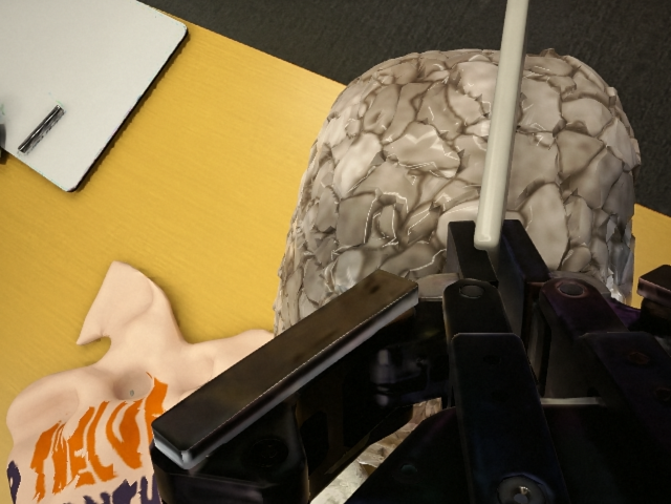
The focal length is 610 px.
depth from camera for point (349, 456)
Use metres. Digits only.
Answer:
0.120
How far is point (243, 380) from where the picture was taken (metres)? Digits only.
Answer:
0.097
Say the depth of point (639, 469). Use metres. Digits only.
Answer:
0.085
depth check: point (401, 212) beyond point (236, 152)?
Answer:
No.
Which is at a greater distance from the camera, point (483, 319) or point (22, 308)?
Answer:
point (22, 308)
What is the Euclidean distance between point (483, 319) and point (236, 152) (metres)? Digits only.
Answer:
0.469
